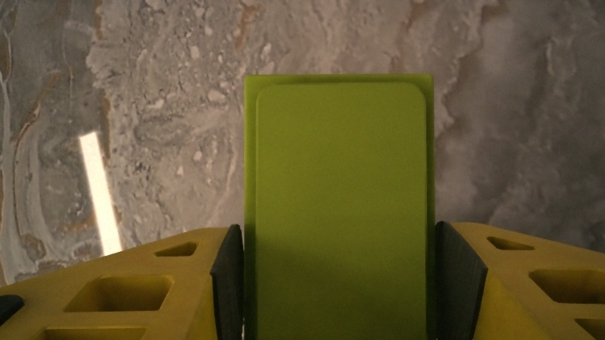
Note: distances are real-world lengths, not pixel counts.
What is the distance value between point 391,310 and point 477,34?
0.089m

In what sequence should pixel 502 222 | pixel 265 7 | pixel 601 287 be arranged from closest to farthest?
pixel 601 287
pixel 502 222
pixel 265 7

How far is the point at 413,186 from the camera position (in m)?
0.083

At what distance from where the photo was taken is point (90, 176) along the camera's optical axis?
0.539 ft

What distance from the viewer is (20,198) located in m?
0.169

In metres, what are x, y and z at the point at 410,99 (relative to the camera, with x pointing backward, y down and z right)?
(-0.083, -0.011, 0.017)

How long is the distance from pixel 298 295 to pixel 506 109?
8.4cm

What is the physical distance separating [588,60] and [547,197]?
3.6cm

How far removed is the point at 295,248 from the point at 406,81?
0.033 m

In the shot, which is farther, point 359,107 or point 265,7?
point 265,7

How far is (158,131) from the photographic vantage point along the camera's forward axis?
16.1 centimetres

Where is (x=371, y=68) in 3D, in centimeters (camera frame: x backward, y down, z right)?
(-14.7, -2.8, 1.9)

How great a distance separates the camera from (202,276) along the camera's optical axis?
0.067 metres

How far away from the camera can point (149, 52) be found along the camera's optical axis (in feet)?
0.542

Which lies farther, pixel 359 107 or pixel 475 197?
pixel 475 197

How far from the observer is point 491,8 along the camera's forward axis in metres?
0.142

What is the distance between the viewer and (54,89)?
0.172 m

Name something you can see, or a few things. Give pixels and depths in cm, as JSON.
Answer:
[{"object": "long lime green toy brick", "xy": [376, 131], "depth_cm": 8.3}]
